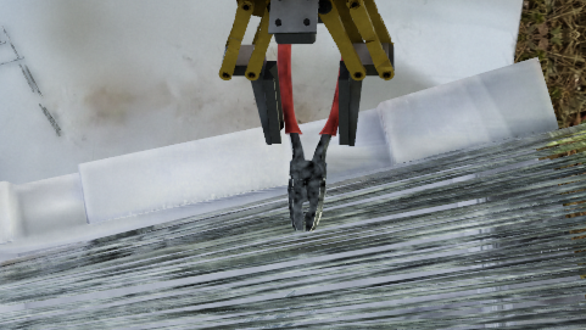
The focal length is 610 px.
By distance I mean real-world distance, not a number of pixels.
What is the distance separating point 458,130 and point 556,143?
76 mm

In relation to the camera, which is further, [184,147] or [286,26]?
[184,147]

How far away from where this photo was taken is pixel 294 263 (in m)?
0.682

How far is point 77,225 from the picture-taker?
589 mm

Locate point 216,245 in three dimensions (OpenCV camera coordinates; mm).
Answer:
(-69, 72, 538)

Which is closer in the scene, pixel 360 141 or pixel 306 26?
pixel 306 26

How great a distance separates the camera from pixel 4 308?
26.28 inches

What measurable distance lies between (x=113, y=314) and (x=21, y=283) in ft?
0.318

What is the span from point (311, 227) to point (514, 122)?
20.2 centimetres

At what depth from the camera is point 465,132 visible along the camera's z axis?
0.535 metres

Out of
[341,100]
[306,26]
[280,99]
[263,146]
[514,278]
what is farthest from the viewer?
[263,146]

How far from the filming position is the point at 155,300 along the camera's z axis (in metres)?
0.538

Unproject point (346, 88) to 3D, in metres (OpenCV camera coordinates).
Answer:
(0.037, -0.053, 0.430)

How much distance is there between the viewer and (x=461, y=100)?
0.537m

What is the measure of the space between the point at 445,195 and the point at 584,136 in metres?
0.119

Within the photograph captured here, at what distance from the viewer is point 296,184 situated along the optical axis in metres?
0.474

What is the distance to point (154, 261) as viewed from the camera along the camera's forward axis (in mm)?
542
